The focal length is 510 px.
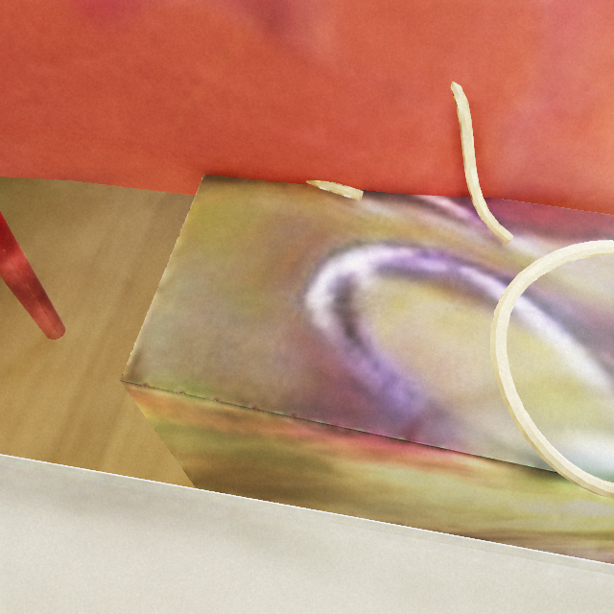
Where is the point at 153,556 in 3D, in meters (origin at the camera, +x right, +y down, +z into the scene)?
(-0.026, 0.042, 0.086)

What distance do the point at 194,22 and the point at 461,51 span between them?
12.2 cm

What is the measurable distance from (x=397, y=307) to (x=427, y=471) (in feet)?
0.267

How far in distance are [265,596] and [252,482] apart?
26.5 cm

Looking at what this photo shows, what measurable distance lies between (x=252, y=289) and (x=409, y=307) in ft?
0.268

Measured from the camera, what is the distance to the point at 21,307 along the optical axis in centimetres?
64.0

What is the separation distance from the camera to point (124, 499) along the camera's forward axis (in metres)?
0.093

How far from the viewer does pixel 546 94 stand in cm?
24.5

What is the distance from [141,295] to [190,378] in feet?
1.454

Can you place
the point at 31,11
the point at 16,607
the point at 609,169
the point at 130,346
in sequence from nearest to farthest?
the point at 16,607, the point at 31,11, the point at 609,169, the point at 130,346

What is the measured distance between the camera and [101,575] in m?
0.084

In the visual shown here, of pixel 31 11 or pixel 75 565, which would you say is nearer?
pixel 75 565

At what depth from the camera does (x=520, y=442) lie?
21.8 cm

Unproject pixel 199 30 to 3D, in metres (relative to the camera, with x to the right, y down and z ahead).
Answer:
(-0.049, -0.126, 0.230)

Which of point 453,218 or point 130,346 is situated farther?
point 130,346

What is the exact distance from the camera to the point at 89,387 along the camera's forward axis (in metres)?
0.577

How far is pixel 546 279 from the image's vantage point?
0.268 meters

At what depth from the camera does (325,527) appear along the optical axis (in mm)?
91

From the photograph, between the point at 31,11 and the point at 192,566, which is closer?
the point at 192,566

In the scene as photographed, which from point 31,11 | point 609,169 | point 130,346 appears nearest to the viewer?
point 31,11

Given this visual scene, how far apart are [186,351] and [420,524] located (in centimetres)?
19.7

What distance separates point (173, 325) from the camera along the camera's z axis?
25.3 cm

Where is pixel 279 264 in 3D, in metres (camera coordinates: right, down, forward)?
(-0.015, -0.023, 0.275)
